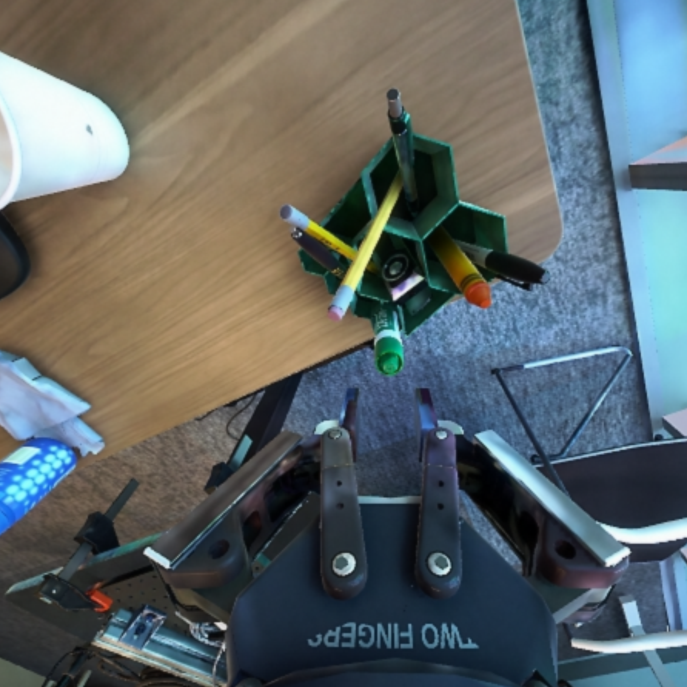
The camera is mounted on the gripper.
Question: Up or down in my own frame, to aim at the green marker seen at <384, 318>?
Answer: Up.

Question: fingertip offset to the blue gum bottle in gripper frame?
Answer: 0.380 m to the left, 0.164 m down, 0.108 m forward.

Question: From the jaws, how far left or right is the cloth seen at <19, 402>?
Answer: 0.398 m to the left.

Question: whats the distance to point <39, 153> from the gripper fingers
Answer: 0.233 m.

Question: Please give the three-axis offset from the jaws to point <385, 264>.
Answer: 0.000 m to the left, 0.055 m up, 0.098 m forward.

